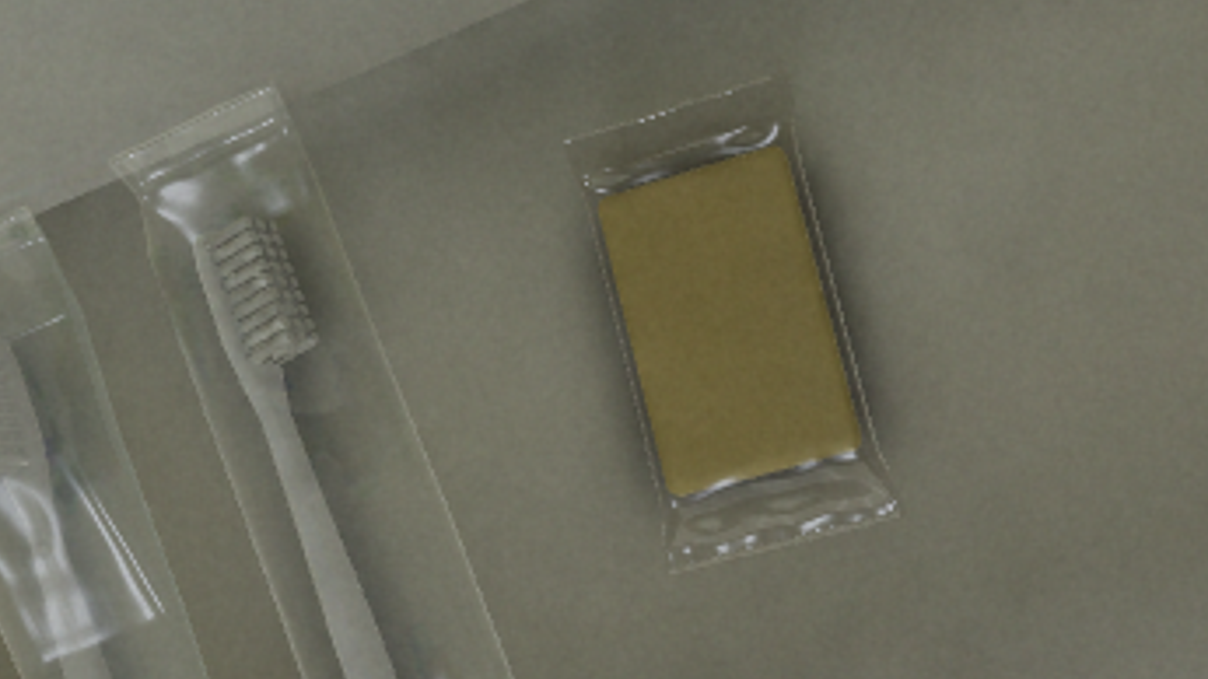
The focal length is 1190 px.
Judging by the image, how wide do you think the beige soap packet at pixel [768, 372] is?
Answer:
3.7 centimetres
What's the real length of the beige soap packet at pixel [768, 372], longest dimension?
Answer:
7.9 centimetres
